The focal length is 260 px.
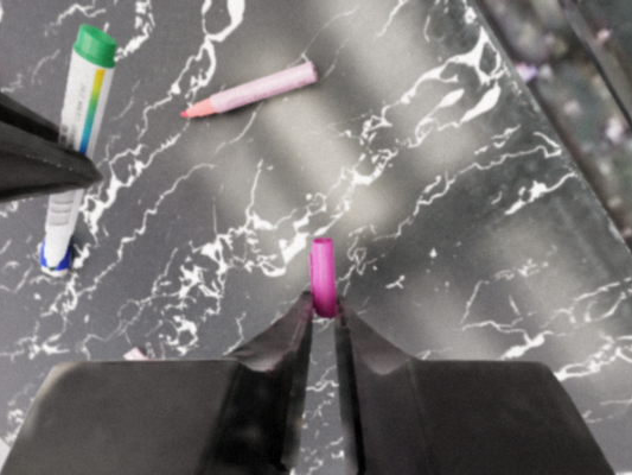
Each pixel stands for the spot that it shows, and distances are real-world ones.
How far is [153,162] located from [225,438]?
0.238m

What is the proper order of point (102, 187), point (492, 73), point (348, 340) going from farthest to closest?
point (102, 187)
point (492, 73)
point (348, 340)

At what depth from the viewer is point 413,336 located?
19.9 centimetres

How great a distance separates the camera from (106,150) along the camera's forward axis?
0.229m

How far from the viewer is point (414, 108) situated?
16.0 centimetres

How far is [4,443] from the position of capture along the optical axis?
1.303 ft

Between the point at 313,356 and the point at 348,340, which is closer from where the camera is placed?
the point at 348,340

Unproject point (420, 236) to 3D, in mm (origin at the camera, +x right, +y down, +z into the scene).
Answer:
(75, 0, 178)

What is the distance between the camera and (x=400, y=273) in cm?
18.9

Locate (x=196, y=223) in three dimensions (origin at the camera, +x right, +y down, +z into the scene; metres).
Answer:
(-0.096, -0.011, 0.225)

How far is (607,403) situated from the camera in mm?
171

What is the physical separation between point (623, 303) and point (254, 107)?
28.1 cm

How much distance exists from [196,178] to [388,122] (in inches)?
5.93

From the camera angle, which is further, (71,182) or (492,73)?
(492,73)

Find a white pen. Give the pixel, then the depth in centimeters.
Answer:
[88, 51], 9.2 centimeters

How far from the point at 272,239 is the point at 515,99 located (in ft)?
0.606

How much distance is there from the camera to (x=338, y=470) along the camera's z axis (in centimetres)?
25.5

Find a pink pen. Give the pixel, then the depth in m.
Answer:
[292, 78], 0.165 m

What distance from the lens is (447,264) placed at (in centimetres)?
17.8

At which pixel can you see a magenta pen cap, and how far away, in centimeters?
[324, 260], 12.9 centimeters
